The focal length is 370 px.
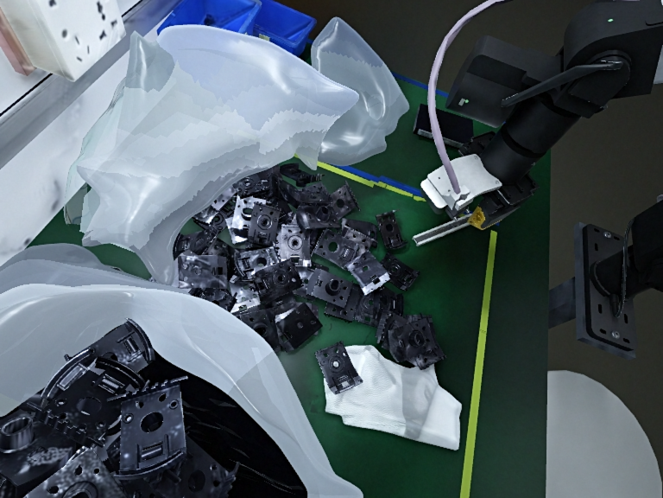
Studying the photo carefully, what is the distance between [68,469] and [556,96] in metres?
0.469

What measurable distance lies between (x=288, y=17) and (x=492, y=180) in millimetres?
488

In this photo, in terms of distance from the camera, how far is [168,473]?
0.762ft

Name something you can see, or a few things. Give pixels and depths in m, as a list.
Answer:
- white cloth (385, 386): 0.429 m
- flat black plate (414, 274): 0.517 m

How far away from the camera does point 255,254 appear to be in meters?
0.453

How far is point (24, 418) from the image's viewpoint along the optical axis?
0.797 feet

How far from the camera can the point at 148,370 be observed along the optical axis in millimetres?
312

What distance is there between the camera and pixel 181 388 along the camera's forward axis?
0.297 meters

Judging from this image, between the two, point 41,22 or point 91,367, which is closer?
point 91,367

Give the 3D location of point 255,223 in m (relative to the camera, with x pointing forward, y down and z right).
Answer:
(0.468, -0.032, -0.095)

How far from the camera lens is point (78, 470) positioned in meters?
0.252

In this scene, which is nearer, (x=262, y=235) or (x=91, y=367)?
(x=91, y=367)

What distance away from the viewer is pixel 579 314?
544 mm

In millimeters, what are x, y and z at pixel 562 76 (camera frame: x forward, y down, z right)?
(311, -144, 192)

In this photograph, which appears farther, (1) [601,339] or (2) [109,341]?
(1) [601,339]

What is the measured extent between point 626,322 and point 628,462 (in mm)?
397

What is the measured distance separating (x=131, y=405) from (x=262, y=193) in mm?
311

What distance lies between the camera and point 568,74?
308mm
